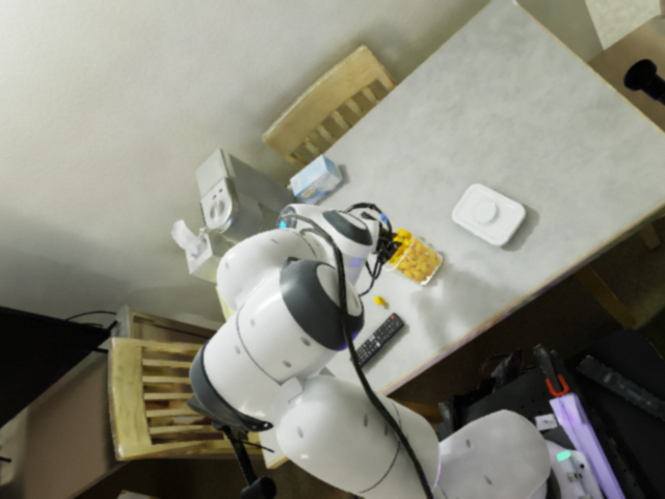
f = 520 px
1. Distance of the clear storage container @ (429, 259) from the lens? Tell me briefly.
1.19 metres from the camera.
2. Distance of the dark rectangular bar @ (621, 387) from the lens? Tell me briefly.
0.94 metres from the camera.
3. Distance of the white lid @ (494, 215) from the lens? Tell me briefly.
1.14 metres from the camera.
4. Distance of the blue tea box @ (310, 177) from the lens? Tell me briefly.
1.50 metres from the camera.
